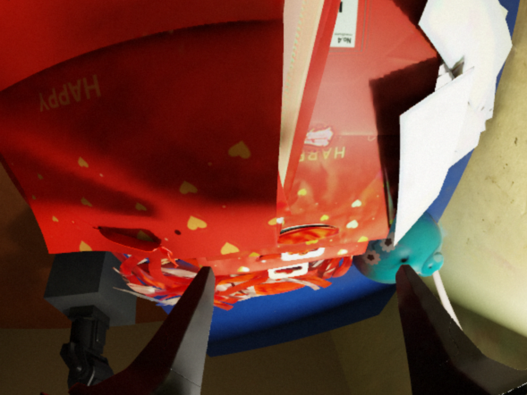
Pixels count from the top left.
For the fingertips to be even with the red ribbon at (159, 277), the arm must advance 9.7 cm.
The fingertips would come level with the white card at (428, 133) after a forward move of 10.3 cm.
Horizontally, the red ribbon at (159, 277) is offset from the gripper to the left.
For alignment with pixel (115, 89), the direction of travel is left.
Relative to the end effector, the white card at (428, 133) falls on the right.
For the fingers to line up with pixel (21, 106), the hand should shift 14.4 cm left.
